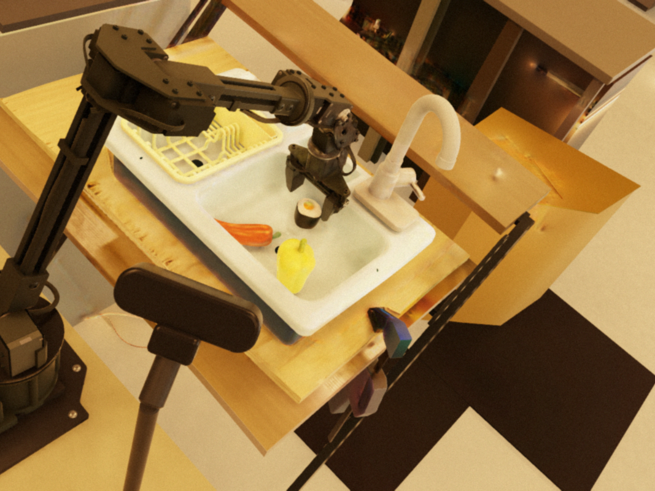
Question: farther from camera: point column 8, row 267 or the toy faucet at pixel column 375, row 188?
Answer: the toy faucet at pixel column 375, row 188

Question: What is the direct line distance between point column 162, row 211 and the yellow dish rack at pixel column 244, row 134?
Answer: ~6.6 in

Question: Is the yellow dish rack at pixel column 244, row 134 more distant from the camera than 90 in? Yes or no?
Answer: no

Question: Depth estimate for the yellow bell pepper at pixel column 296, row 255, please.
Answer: ~30.6 in

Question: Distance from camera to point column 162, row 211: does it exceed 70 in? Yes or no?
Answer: no

